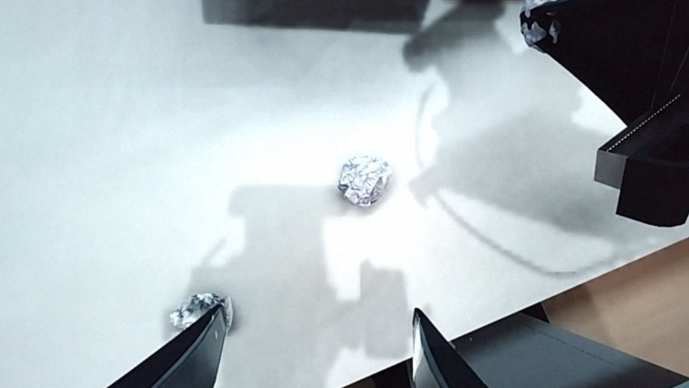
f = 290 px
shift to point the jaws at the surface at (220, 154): 3.4 inches to the left / 0.9 inches up
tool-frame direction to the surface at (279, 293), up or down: down
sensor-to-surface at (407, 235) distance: 8.2 inches
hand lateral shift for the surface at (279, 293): 1.6 inches to the left
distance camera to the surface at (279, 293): 8.1 inches
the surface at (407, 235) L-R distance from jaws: 2.0 inches to the right
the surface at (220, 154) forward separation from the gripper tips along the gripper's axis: 5.1 inches
